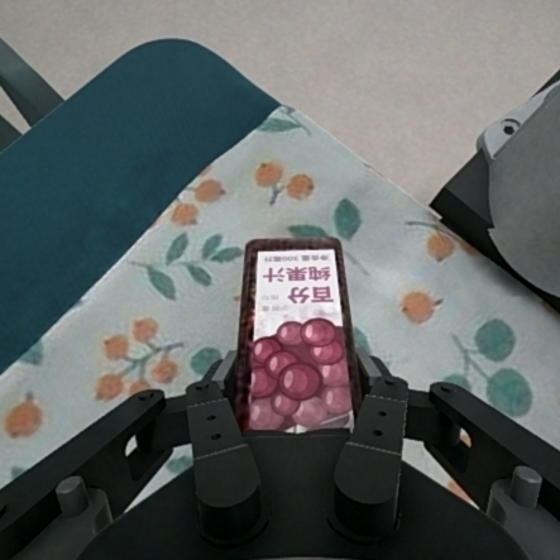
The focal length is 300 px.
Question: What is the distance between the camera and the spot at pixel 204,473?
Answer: 0.054m

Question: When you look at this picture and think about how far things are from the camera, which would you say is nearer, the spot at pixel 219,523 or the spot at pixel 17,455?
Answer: the spot at pixel 219,523

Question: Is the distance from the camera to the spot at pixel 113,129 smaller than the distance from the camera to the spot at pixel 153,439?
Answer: nope

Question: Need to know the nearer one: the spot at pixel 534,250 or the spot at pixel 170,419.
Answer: the spot at pixel 170,419

